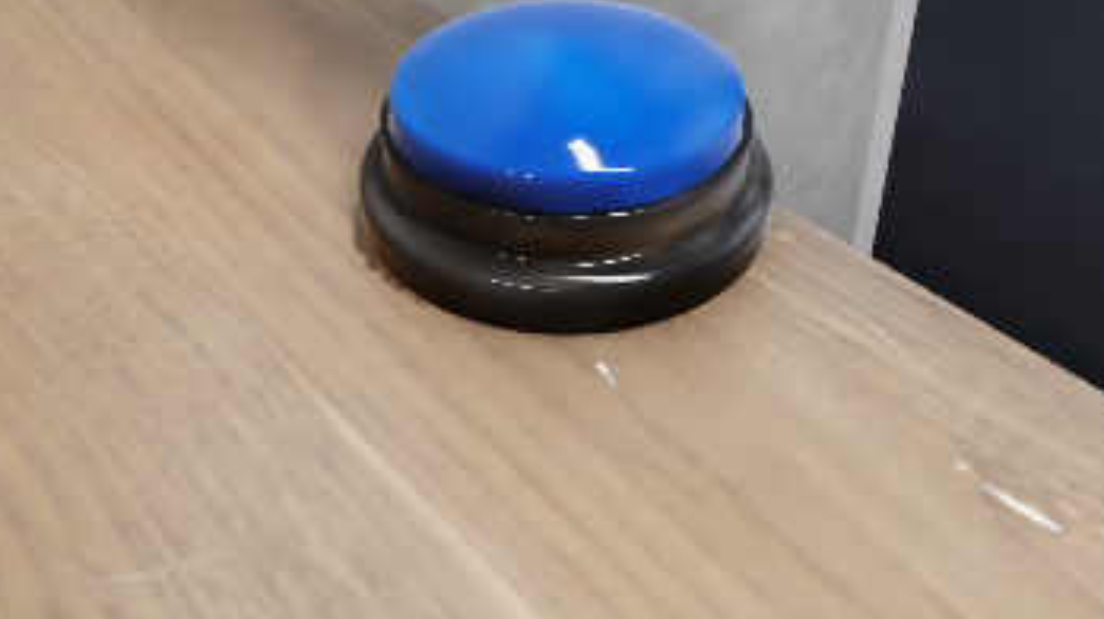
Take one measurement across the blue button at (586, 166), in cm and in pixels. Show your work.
Real size ≈ 8.8 cm
Edges: (358, 166), (774, 166)
Apparent size = 774 − 358 = 416 px
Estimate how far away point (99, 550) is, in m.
0.194
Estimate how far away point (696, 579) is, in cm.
18.9
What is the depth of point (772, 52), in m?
1.225
